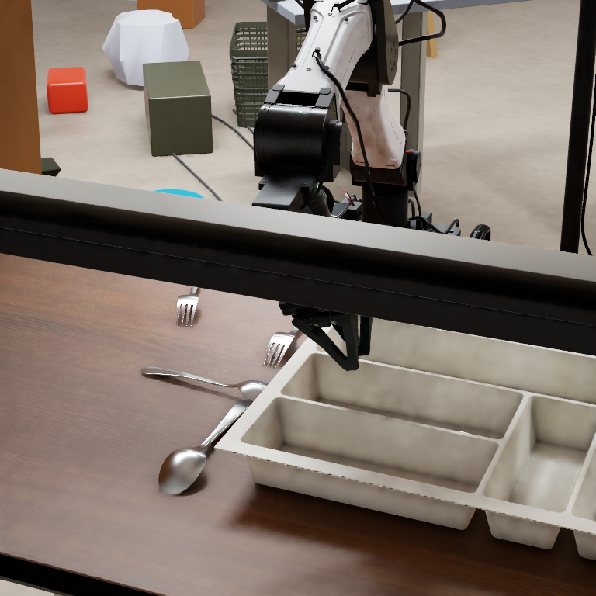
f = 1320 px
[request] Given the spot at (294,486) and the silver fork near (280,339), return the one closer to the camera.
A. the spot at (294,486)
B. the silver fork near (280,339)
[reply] A. the spot at (294,486)
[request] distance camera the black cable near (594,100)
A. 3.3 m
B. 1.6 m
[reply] B. 1.6 m
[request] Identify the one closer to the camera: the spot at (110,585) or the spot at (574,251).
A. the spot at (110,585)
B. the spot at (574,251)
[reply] A. the spot at (110,585)
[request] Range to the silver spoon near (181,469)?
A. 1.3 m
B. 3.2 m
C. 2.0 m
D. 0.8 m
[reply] A. 1.3 m
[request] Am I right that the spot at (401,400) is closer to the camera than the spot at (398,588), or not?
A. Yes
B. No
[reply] B. No
